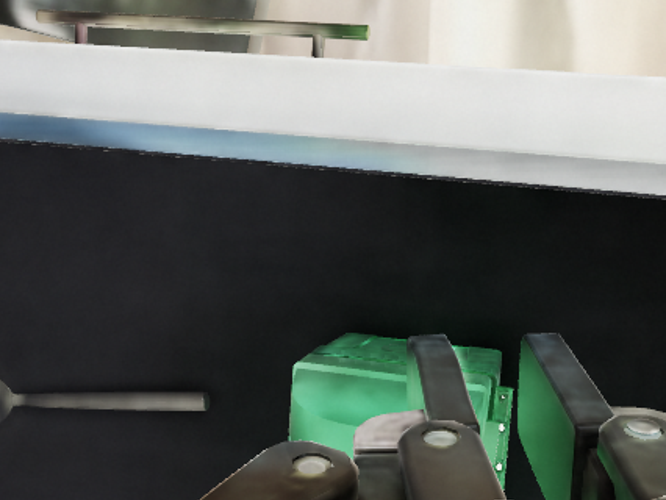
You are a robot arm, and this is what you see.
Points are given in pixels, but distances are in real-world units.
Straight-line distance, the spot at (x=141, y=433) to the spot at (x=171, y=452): 2 cm.
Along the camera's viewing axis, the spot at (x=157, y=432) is 45 cm out.
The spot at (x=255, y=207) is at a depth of 42 cm.
